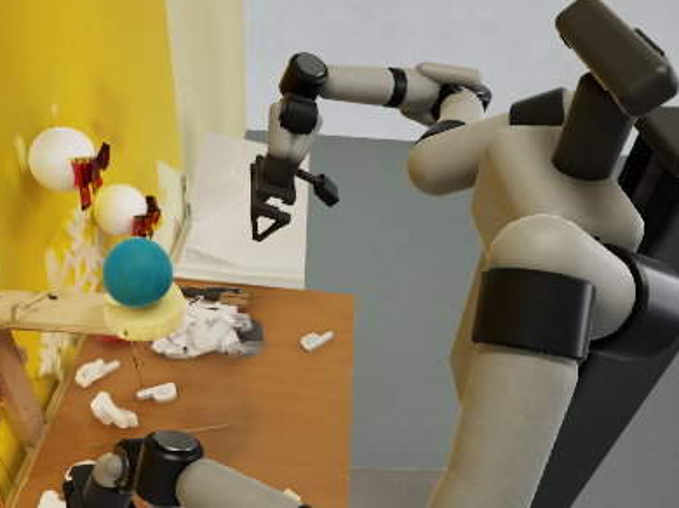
### Do you know how wide the blue ball at (140, 274) is? In inches, please. Reply in plain English.
I'd estimate 3.2 in.

### Measure the width of the white foam ball at (110, 209) from the image. In inches, please. Reply in plain English.
It measures about 3.6 in.

### Find the depth of the blue ball at (140, 274). In inches, please. Reply in plain English.
Depth: 27.3 in.

